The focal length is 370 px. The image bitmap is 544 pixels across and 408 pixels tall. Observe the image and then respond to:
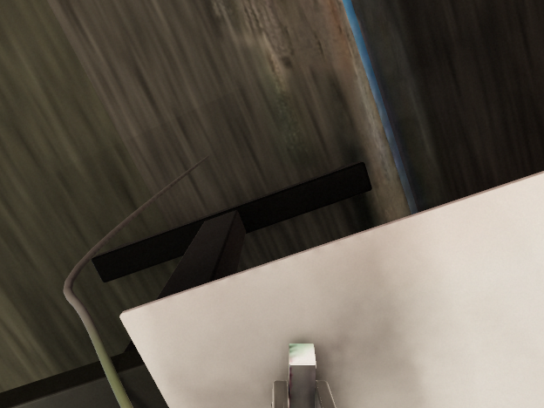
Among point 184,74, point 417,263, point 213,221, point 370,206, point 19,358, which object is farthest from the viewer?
point 19,358

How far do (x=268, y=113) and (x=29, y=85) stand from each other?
0.54m

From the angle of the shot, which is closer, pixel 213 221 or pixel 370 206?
pixel 213 221

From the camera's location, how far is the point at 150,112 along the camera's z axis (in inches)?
33.64

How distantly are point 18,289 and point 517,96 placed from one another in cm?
131.1

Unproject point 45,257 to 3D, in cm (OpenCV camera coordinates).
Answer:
(-58.0, 13.8, 94.8)

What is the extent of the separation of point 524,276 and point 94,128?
0.89m

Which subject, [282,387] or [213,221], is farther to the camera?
[213,221]

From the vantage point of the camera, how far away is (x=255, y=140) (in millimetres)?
869

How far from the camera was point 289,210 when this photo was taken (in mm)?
809

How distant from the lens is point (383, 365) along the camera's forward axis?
195 mm

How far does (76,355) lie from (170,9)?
92.5cm

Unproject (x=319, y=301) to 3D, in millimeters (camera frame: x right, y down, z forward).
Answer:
(24, 49, 186)

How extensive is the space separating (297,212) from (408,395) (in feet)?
2.02

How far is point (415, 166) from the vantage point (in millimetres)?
882

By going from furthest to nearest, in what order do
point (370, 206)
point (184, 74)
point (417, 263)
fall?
1. point (370, 206)
2. point (184, 74)
3. point (417, 263)

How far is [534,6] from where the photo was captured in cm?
79.4

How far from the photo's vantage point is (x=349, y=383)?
0.20 metres

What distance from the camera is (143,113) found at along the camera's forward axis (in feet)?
2.81

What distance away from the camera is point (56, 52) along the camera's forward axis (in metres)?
0.82

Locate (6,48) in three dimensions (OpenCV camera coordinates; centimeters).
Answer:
(-57.8, -33.8, 82.3)

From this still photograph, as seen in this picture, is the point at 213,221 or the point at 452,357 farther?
the point at 213,221

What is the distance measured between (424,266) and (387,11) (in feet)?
2.55
